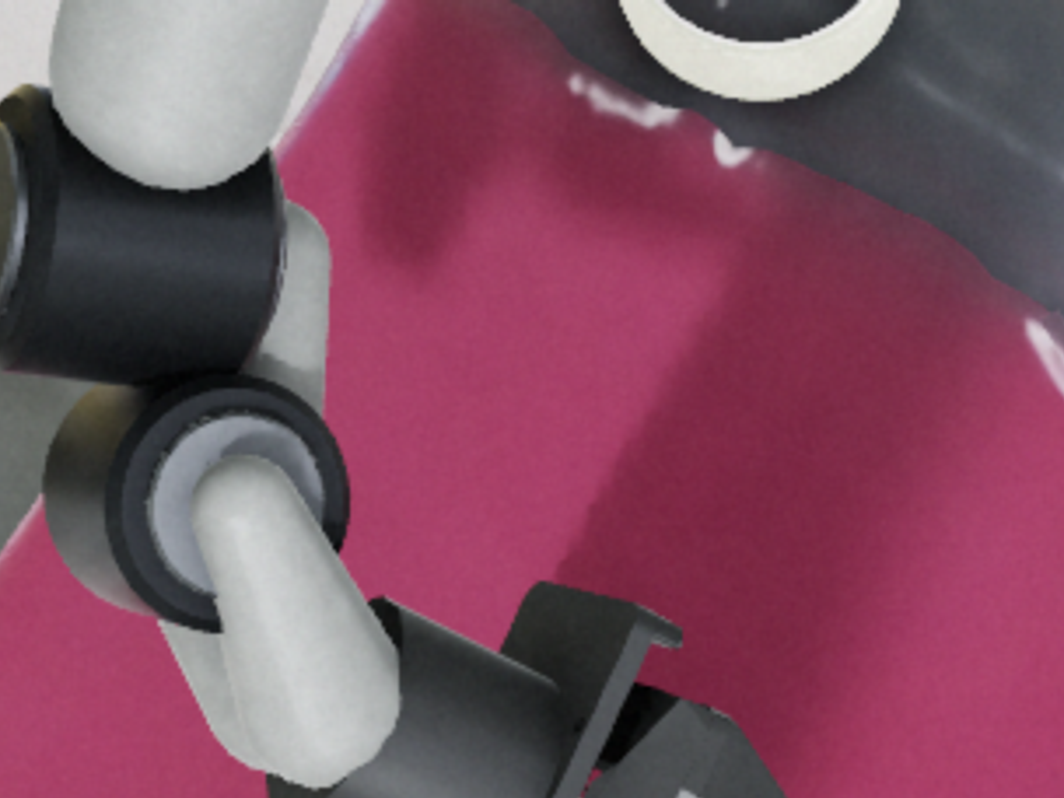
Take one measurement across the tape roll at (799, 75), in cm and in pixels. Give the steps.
Actual span ≈ 6.4 cm
Opposite edges: (648, 50), (871, 50)
Span in the image = 871 - 648 = 223 px
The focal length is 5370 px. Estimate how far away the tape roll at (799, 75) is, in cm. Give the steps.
Distance = focal length × actual span / span in the image = 5370 × 6.4 / 223 = 154.1 cm
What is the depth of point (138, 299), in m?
1.170
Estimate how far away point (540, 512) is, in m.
1.530
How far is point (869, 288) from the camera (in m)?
1.537
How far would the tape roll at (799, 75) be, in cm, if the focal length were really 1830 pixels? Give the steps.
Distance = focal length × actual span / span in the image = 1830 × 6.4 / 223 = 52.5 cm
